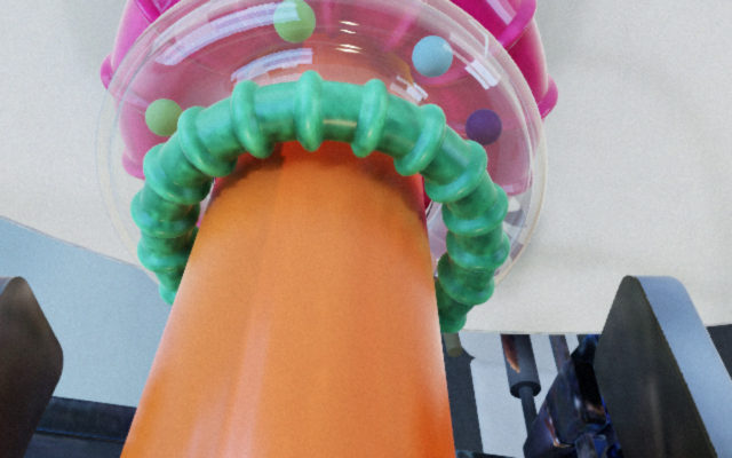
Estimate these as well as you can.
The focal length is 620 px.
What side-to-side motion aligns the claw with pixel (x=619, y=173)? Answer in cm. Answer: 10.9cm right.
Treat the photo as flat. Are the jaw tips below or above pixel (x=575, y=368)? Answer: Above.
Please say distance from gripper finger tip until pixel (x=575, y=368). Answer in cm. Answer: 33.3cm.
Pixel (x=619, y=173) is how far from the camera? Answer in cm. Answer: 25.4cm.
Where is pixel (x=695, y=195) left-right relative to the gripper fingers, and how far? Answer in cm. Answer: 14.4cm right.
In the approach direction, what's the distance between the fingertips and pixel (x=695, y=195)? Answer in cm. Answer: 12.9cm.
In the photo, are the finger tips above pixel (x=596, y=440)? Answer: Yes.
